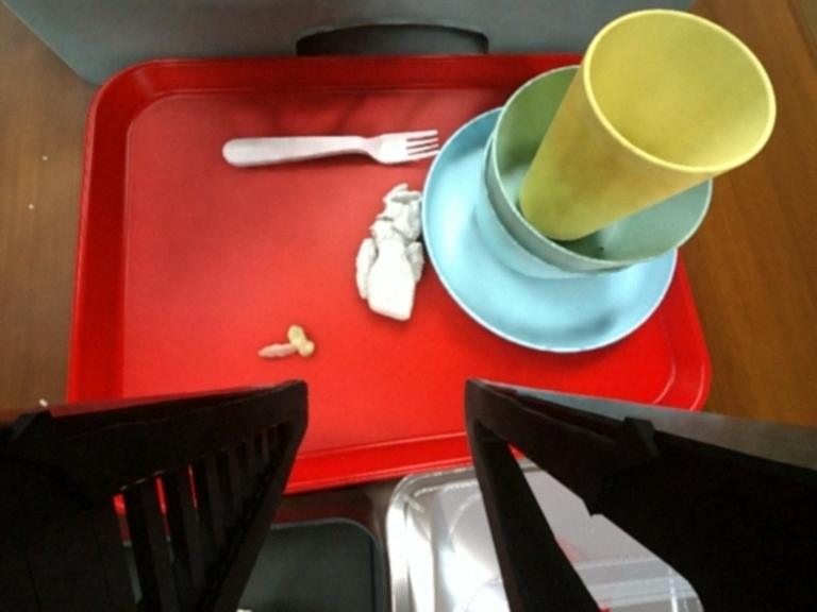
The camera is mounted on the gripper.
Check whether the width of the crumpled white napkin is under 74mm. Return a boolean. True
What's the biggest dimension of the crumpled white napkin? I need it in mm. The longest side of the crumpled white napkin is approximately 85mm.
Estimate the real-world distance between the crumpled white napkin @ [397, 275] and the white fork @ [246, 150]. I need it in mm. The estimated distance from the white fork @ [246, 150] to the crumpled white napkin @ [397, 275] is 149mm.
Which of these two is further from the camera: the white fork, the yellow cup @ [628, 131]? Given the white fork and the yellow cup @ [628, 131], the farther one from the lens is the white fork.
the depth at the light blue bowl @ [493, 231]? I need it in mm. From where the picture was taken, the light blue bowl @ [493, 231] is about 170mm away.
